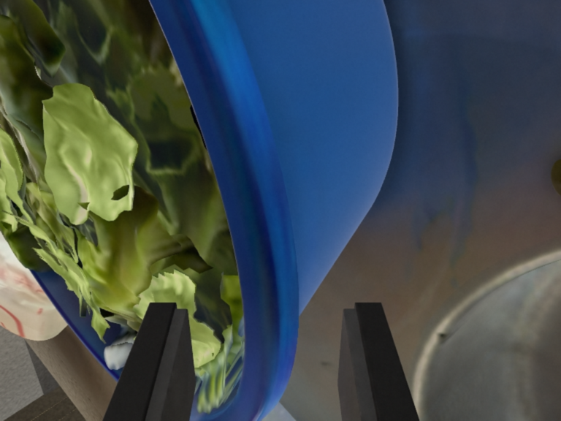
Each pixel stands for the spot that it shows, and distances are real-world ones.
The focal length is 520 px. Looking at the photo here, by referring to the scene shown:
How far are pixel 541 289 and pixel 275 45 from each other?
277 mm

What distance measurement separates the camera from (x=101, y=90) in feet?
0.753

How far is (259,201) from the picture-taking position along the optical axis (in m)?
0.122

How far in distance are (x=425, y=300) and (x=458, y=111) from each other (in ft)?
0.359

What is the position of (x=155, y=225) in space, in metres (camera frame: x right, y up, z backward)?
(-0.042, -0.005, -0.178)

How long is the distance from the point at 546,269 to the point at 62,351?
120.2 centimetres

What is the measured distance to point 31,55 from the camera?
0.204 meters

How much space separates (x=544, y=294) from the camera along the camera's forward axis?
1.117 feet

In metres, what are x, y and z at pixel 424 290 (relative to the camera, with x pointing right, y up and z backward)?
(0.077, -0.043, -0.278)

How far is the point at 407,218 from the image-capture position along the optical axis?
0.869 feet

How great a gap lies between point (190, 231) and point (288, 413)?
0.300 metres

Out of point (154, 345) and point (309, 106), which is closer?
point (154, 345)

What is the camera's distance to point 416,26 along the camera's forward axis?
0.708ft

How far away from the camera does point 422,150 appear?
0.240 m

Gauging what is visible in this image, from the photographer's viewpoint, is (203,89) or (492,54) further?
(492,54)

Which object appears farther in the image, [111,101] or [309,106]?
[111,101]

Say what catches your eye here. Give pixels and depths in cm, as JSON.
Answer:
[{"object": "green lettuce leaf", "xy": [98, 326], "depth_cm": 26.0}]

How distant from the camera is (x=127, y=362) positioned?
11.2 centimetres
